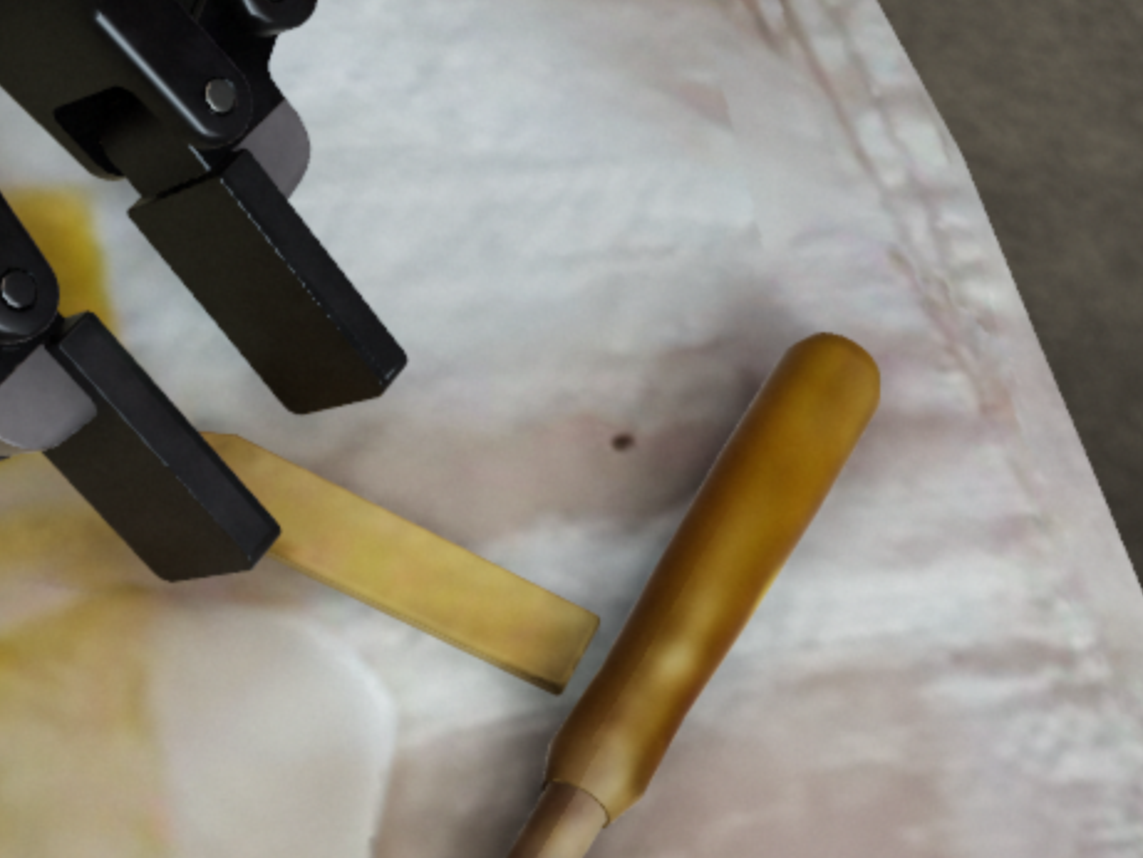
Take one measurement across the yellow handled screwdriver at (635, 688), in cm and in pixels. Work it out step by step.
Actual span ≈ 1.3 cm
Edges: (600, 668), (684, 717)
Span in pixels = √((684 - 600)² + (717 - 668)²) = 97 px
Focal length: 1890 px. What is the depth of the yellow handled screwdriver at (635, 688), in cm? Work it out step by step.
Depth = focal length · actual span / span in pixels = 1890 · 1.3 / 97 = 25.3 cm
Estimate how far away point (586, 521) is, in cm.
27.8
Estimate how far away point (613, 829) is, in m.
0.249
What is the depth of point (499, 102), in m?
0.328
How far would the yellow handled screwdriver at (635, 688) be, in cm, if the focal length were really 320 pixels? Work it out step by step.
Depth = focal length · actual span / span in pixels = 320 · 1.3 / 97 = 4.3 cm
